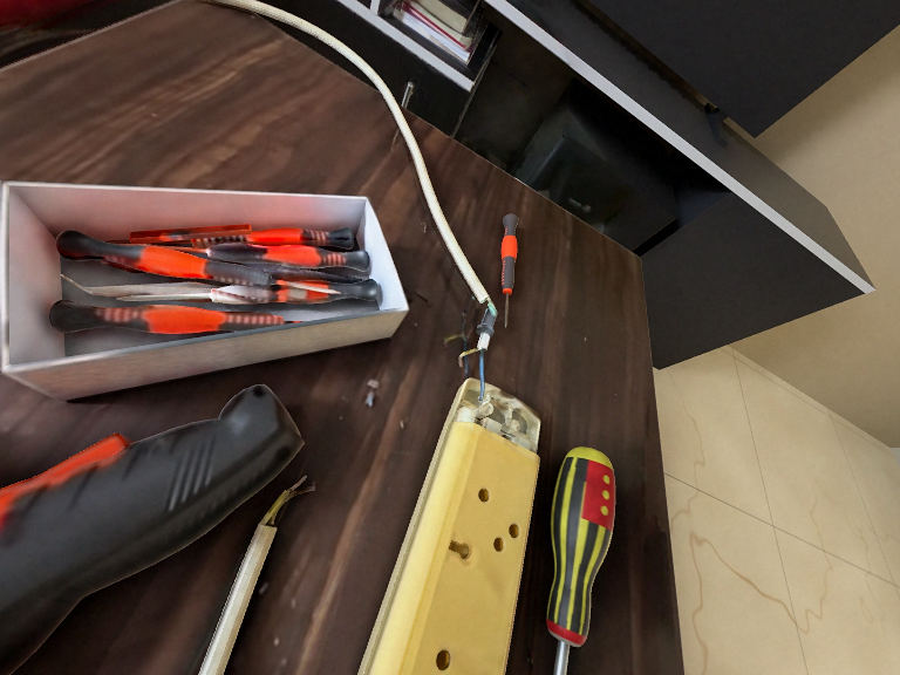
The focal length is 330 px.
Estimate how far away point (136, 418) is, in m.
0.152
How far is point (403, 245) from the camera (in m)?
0.262
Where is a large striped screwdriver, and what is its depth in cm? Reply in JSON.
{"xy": [571, 540], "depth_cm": 18.8}
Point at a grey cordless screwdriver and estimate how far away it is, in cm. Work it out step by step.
Pixel: (141, 489)
Edge pixels: (78, 452), (158, 562)
Size in pixels = √((158 - 78)² + (562 - 452)²) = 136 px
Actual size ≈ 4.8 cm
Distance from the camera = focal length · actual size / size in pixels = 330 · 4.8 / 136 = 11.6 cm
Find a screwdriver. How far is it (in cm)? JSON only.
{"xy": [244, 293], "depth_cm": 18.2}
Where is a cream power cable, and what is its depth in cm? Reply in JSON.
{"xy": [478, 291], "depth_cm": 24.3}
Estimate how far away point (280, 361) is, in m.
0.188
